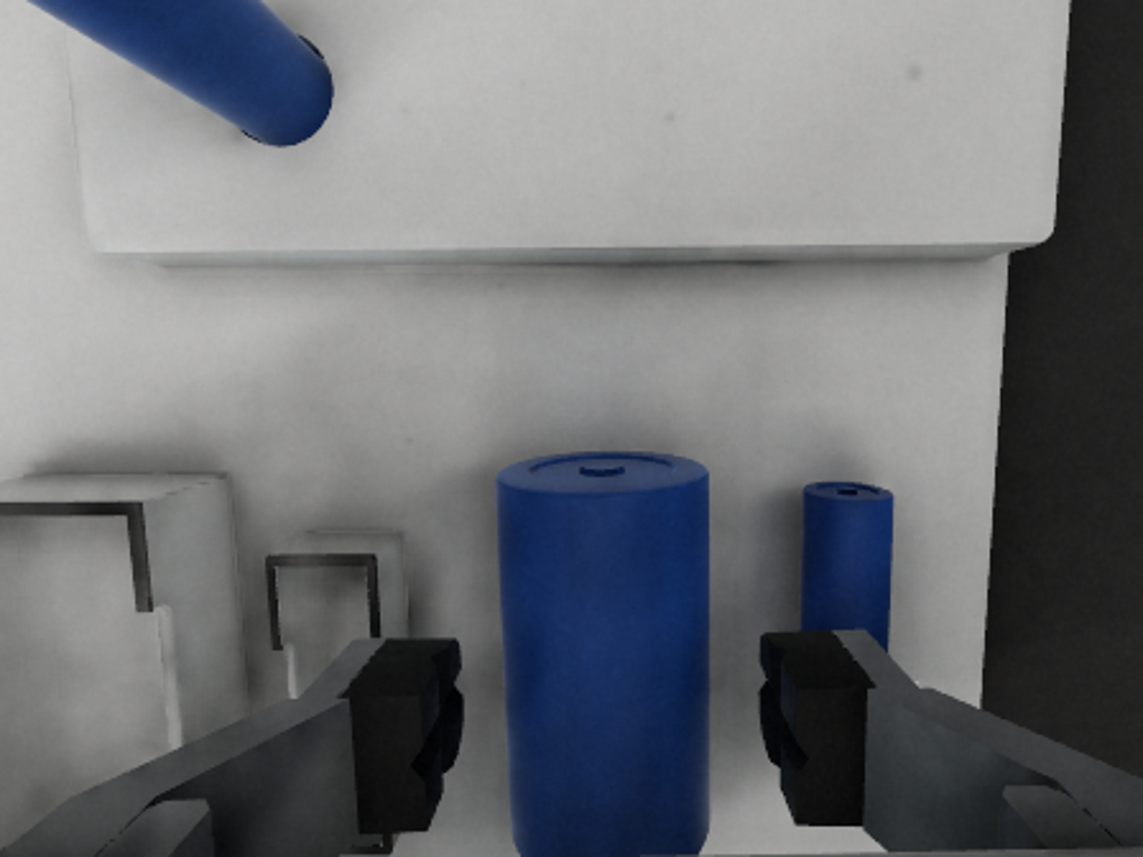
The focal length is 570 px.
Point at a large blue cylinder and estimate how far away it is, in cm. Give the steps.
Position in the image: (626, 776)
Opposite edges: (502, 656), (708, 654)
Size in pixels = √((708 - 502)² + (656 - 654)²) = 206 px
Real size ≈ 3.0 cm
Depth = focal length × real size / size in pixels = 570 × 3.0 / 206 = 8.3 cm
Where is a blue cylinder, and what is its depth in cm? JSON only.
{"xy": [225, 52], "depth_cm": 6.6}
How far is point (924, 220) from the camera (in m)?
0.09
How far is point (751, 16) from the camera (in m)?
0.08
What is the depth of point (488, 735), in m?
0.11
